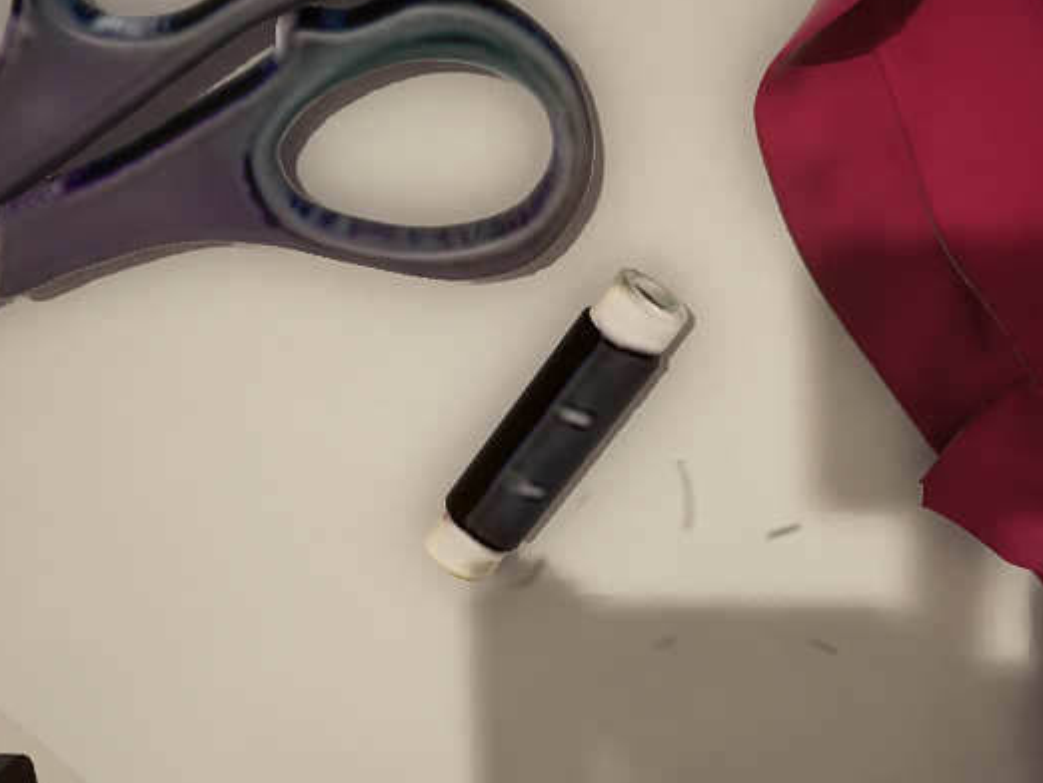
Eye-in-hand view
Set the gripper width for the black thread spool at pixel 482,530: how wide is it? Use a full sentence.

To grasp the black thread spool at pixel 482,530, the gripper must open about 15 millimetres.

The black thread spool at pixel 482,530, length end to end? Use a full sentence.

The estimate for the length of the black thread spool at pixel 482,530 is 62 millimetres.

